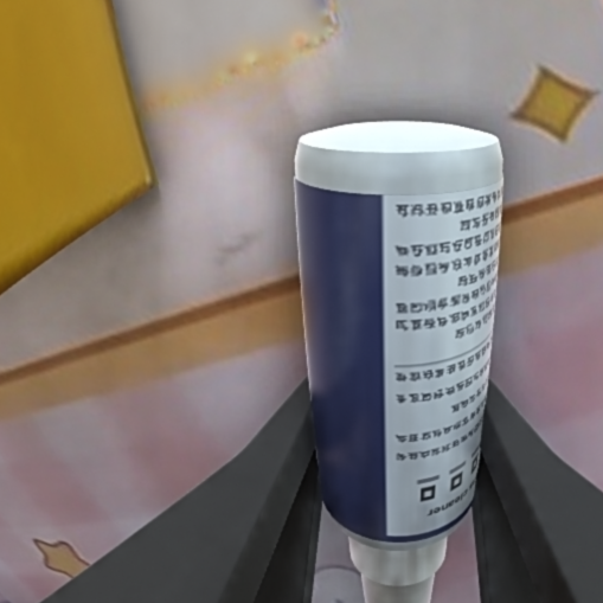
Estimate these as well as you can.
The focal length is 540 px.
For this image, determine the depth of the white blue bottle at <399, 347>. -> 2.9 in.
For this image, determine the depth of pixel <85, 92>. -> 3.2 in.
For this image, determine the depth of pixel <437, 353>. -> 3.0 in.
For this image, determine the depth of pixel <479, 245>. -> 2.8 in.
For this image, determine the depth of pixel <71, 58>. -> 3.0 in.
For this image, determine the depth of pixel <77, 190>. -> 3.0 in.
